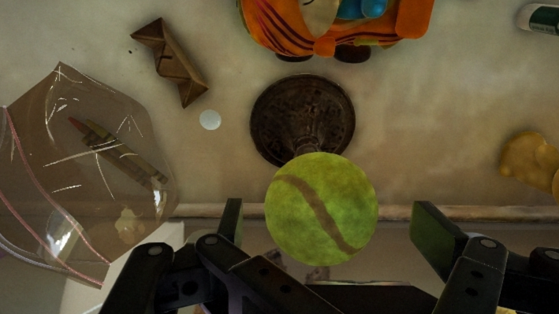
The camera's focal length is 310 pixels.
Which is nearest the camera out of the tennis ball at [305, 222] and the glass drop at [210, 117]?

Pretty sure it's the tennis ball.

How far do you reckon the green marker at [535, 20] is from the spot at pixel [481, 270] in mm?

Somewhere around 218 mm.

Let me know the depth of the clear plastic bag at [71, 158]. (Unit: mm)

Estimated at 201 mm.

What distance is the yellow bunny toy at [522, 158] from the camera at in mm?

I'd estimate 276 mm.

how far is it the clear plastic bag at [71, 158] to the tennis ball at [305, 222]
(Unit: mm)

Around 159 mm, point to point.

The spot at pixel [538, 85] further away than the green marker at [535, 20]? True or false?

true

How far off is the dark candle stand at [305, 116] from whoever took this picture in mm?

I'd say 255 mm.

